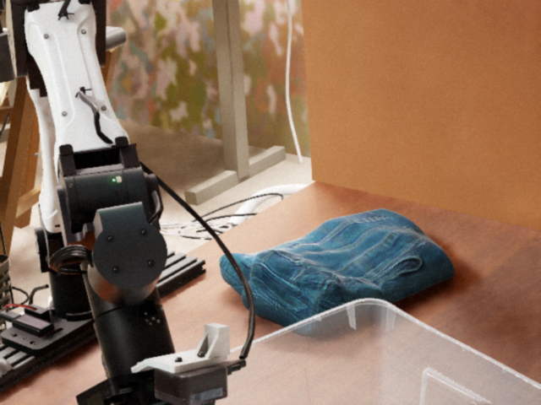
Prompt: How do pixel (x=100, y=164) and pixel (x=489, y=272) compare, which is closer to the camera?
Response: pixel (x=100, y=164)

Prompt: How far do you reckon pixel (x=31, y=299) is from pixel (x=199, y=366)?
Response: 59 centimeters

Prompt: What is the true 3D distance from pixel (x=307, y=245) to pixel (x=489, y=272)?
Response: 24 centimeters

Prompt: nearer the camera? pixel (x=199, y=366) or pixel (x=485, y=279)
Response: pixel (x=199, y=366)

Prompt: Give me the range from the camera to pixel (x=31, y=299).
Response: 136 centimeters

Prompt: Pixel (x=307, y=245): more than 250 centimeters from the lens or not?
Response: no

